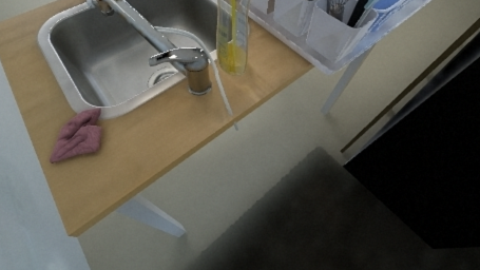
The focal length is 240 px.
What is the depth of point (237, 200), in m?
1.22
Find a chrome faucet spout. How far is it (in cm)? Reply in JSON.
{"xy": [125, 8], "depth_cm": 43.7}
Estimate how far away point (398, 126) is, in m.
0.89
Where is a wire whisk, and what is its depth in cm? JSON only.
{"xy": [336, 12], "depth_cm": 41.6}
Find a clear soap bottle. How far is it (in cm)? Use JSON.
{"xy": [234, 44], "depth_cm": 43.1}
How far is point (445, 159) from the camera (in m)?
0.82
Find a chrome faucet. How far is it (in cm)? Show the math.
Location: (199, 62)
Edges: (148, 59), (208, 59)
Span in pixels = 208 - 148 = 60 px
True span ≈ 10.3 cm
Depth = focal length * true span / span in pixels = 240 * 10.3 / 60 = 41.2 cm
